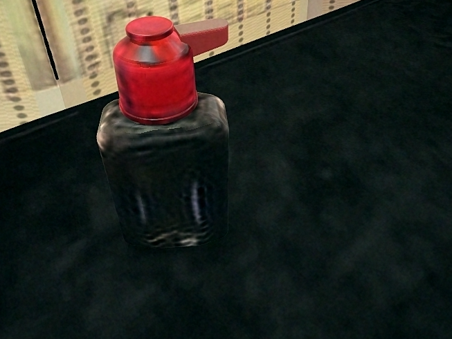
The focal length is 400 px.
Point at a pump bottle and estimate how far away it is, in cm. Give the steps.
Pixel: (182, 173)
Endpoints: (106, 176), (228, 166)
Size in pixels = sqrt((228 - 106)^2 + (176 - 166)^2) = 122 px
Actual size: about 4.8 cm
Depth = focal length * actual size / size in pixels = 400 * 4.8 / 122 = 15.7 cm
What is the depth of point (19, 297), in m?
0.169
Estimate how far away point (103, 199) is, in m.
0.210
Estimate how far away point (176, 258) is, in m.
0.181
